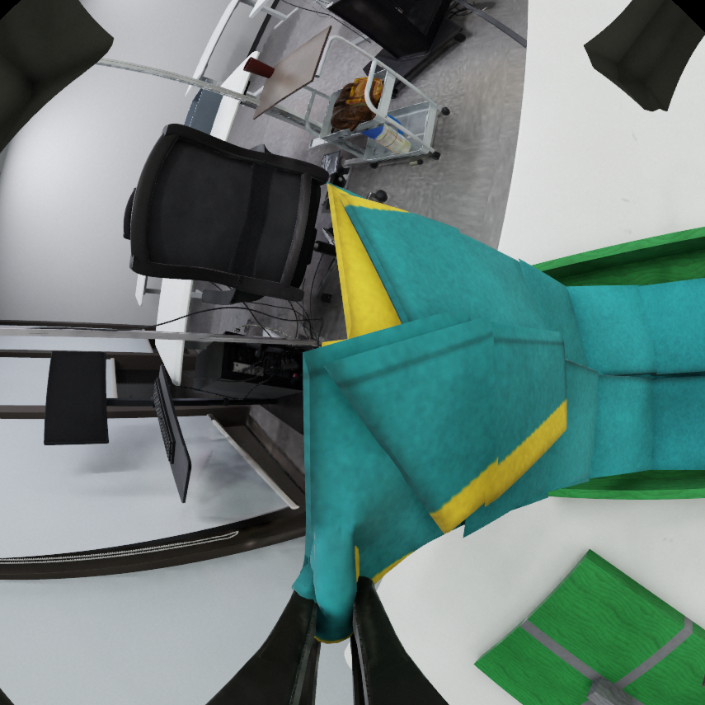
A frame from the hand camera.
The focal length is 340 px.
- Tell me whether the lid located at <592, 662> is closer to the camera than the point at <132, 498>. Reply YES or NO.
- YES
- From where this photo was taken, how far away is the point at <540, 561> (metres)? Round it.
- Around 0.27 m
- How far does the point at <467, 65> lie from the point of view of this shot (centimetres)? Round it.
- Around 113 cm
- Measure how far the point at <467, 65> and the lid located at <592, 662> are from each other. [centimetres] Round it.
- Around 195 cm
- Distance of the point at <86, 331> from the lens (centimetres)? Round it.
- Around 101 cm
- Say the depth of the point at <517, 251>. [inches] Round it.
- Around 12 in
